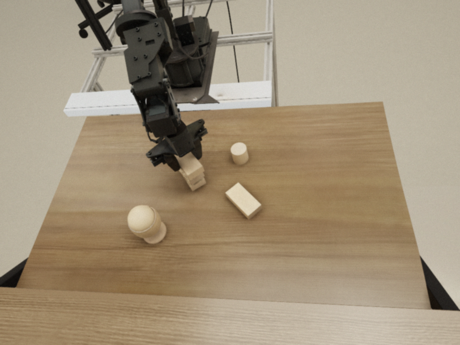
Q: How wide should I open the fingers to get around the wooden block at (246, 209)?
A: About 3.2 centimetres.
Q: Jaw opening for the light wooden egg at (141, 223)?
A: About 4.0 centimetres.
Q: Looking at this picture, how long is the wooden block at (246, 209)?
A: About 6.2 centimetres.
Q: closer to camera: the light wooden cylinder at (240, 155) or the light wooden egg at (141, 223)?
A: The light wooden egg.
